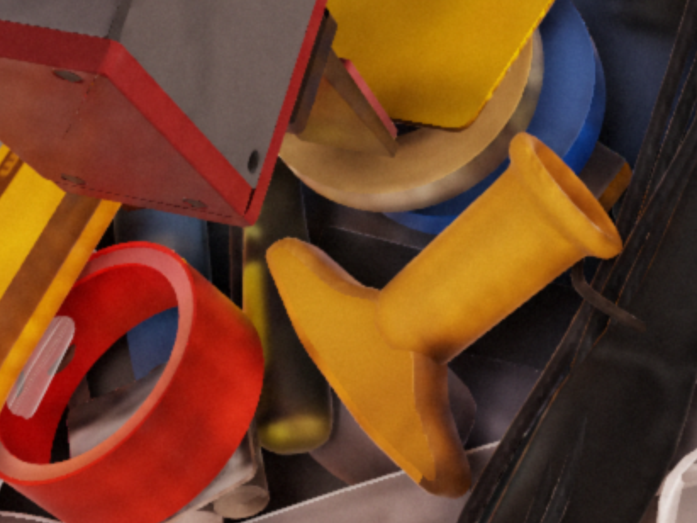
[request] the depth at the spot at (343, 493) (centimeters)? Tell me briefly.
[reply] Relative to the camera, the spot at (343, 493) sits at a depth of 49.9 cm.
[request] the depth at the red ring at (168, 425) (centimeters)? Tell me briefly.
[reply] Relative to the camera, the red ring at (168, 425) sits at a depth of 47.6 cm.
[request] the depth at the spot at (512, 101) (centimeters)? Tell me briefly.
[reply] Relative to the camera, the spot at (512, 101) sits at a depth of 48.3 cm.
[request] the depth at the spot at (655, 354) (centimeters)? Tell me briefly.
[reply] Relative to the camera, the spot at (655, 354) sits at a depth of 46.6 cm.
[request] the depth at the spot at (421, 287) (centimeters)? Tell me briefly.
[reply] Relative to the camera, the spot at (421, 287) sits at a depth of 47.2 cm.
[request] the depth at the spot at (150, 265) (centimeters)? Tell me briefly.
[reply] Relative to the camera, the spot at (150, 265) sits at a depth of 50.5 cm.
